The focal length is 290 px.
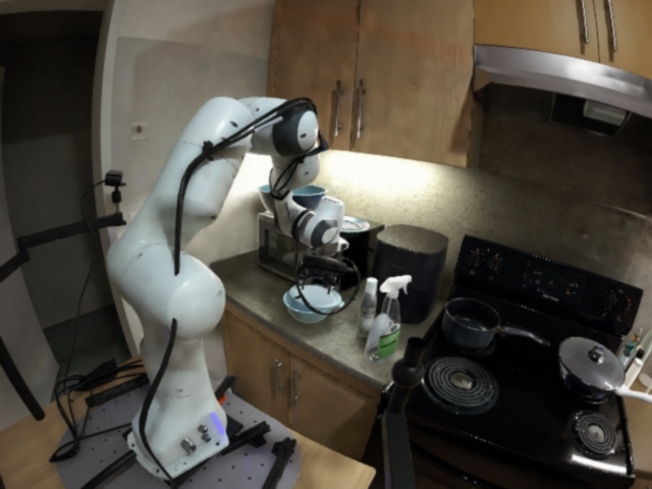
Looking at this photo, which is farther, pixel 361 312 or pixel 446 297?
pixel 446 297

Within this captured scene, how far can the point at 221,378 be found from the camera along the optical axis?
1404mm

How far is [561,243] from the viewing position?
0.855 metres

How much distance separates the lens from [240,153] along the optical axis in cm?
40.8

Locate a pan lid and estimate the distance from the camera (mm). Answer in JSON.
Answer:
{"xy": [609, 369], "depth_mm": 526}

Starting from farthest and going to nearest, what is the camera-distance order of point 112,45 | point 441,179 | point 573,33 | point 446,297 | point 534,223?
point 446,297 → point 441,179 → point 534,223 → point 112,45 → point 573,33

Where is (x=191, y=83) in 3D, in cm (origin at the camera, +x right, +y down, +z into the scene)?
(-49.0, -58.7, 88.3)

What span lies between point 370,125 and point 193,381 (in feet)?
2.906

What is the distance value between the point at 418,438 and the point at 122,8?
5.018ft

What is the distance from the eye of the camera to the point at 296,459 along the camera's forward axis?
47.1 centimetres

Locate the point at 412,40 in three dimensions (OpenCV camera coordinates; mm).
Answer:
(273, -647, 752)

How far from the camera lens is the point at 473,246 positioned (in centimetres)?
97.6

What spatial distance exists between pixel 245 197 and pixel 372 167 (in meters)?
0.582

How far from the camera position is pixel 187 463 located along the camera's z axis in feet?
1.274

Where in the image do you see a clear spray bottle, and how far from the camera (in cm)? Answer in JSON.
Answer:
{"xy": [374, 349], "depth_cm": 81.0}

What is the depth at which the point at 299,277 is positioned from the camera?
1000 millimetres

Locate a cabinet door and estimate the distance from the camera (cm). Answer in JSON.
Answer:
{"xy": [400, 44], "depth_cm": 77.8}

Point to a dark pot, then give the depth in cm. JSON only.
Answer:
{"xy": [471, 331], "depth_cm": 77.6}

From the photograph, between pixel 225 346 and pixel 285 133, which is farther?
pixel 225 346

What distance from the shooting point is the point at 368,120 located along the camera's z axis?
3.039 ft

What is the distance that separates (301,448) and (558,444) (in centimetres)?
62.4
